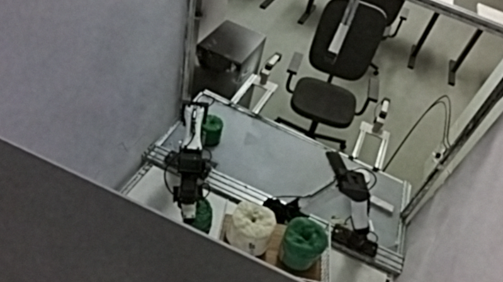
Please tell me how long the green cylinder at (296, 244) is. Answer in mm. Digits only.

153

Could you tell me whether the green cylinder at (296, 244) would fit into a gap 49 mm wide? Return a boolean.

false

